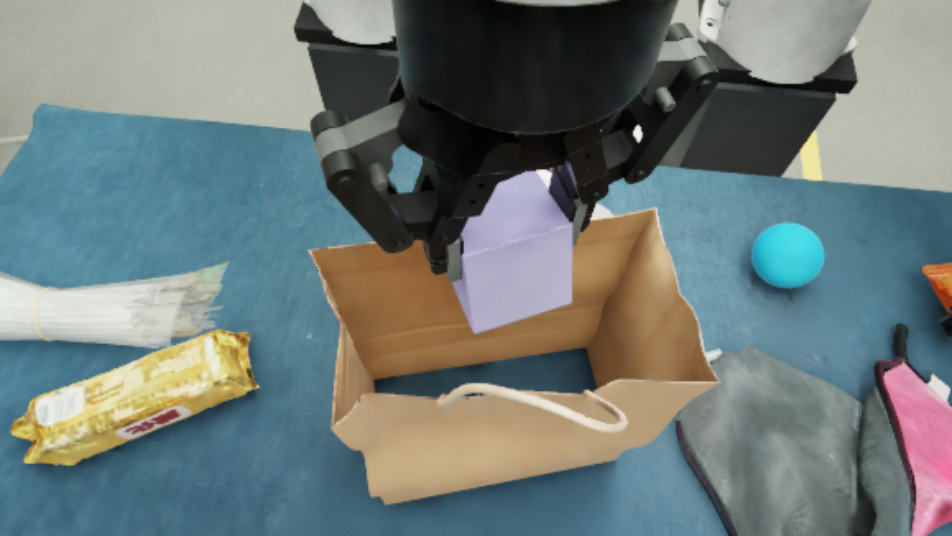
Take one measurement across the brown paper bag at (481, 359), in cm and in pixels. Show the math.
True span ≈ 20.5 cm
Opposite edges: (335, 378), (700, 331)
Span in the image = √((700 - 335)² + (378 - 331)²) = 368 px
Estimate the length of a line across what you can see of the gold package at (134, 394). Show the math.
True span ≈ 6.2 cm
Opposite edges: (123, 365), (149, 432)
Span in the image = √((149 - 123)² + (432 - 365)²) = 72 px
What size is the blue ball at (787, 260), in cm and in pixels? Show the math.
True span ≈ 6.0 cm
Opposite edges: (787, 223), (787, 287)
Span in the image = 287 - 223 = 64 px
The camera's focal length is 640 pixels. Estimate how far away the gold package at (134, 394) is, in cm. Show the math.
Depth = focal length · true span / span in the image = 640 · 6.2 / 72 = 55.1 cm
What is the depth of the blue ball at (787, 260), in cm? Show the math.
Depth = focal length · true span / span in the image = 640 · 6.0 / 64 = 60.0 cm
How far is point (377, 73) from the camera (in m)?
0.82
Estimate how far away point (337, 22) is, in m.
0.77
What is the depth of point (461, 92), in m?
0.16
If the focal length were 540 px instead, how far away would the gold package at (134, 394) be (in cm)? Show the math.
Depth = focal length · true span / span in the image = 540 · 6.2 / 72 = 46.5 cm
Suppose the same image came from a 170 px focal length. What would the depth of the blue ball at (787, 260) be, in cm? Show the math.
Depth = focal length · true span / span in the image = 170 · 6.0 / 64 = 15.9 cm
